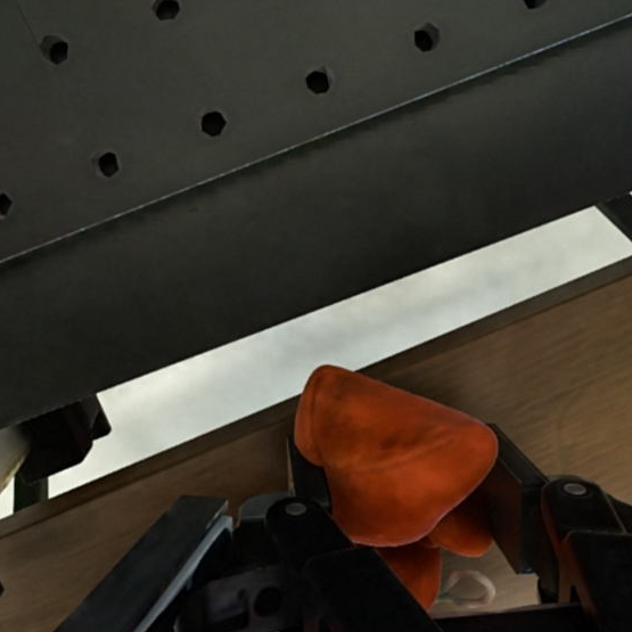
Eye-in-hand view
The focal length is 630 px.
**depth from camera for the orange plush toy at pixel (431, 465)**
14 cm

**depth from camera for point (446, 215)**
16 cm

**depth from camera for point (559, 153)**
16 cm

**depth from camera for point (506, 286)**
92 cm

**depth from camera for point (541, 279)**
92 cm

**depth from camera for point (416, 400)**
16 cm

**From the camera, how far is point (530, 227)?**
16 cm

